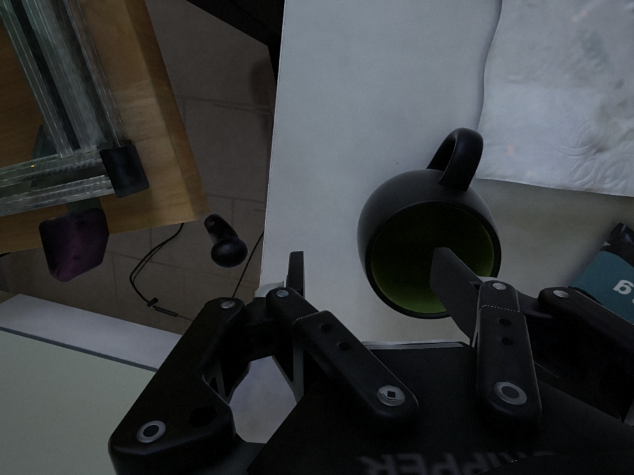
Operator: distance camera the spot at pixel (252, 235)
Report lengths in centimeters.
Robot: The camera is 120.7cm from the spot at pixel (252, 235).
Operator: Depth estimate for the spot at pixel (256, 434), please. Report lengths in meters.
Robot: Around 0.984m.
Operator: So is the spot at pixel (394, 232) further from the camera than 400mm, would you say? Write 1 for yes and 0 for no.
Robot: 0
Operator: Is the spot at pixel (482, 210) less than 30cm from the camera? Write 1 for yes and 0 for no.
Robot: 1
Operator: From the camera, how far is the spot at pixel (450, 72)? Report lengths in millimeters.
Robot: 284mm or so.
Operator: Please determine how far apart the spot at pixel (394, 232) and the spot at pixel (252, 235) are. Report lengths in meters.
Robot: About 0.927m.
